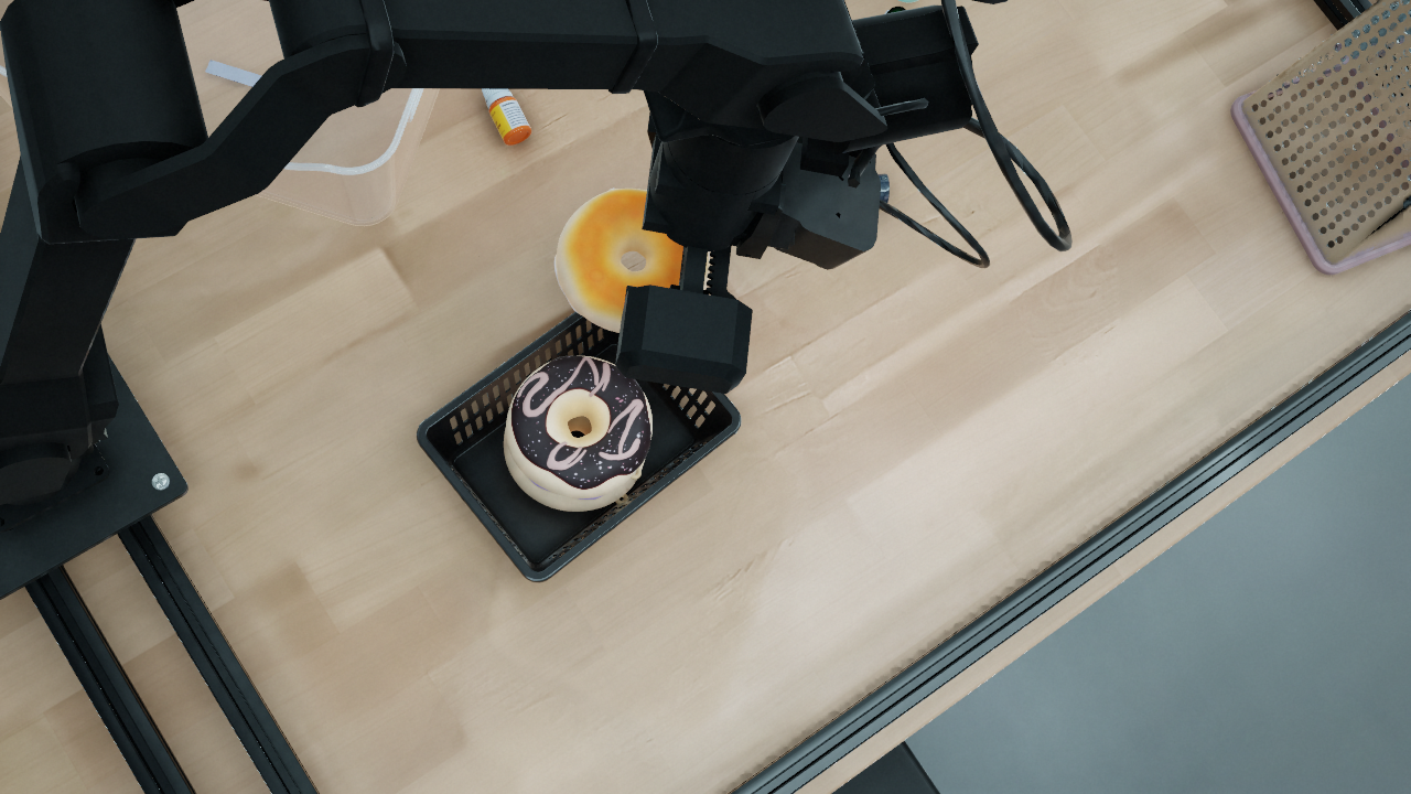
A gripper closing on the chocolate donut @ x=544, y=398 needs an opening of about eight centimetres.
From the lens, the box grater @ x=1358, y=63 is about ninety-three centimetres away.
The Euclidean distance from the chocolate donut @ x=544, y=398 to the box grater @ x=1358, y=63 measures fifty-four centimetres.
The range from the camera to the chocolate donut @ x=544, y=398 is eighty-four centimetres.
